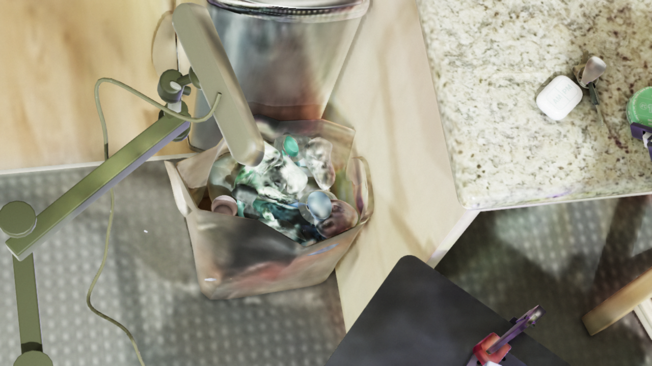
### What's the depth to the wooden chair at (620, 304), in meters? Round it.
The estimated depth of the wooden chair at (620, 304) from the camera is 2.3 m.

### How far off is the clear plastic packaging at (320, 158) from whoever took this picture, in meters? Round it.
Seen from the camera, the clear plastic packaging at (320, 158) lies at a depth of 2.2 m.

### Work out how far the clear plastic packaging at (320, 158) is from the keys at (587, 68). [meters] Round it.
The actual distance between the clear plastic packaging at (320, 158) and the keys at (587, 68) is close to 0.7 m.

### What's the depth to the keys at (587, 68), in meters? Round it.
The keys at (587, 68) lies at roughly 1.6 m from the camera.

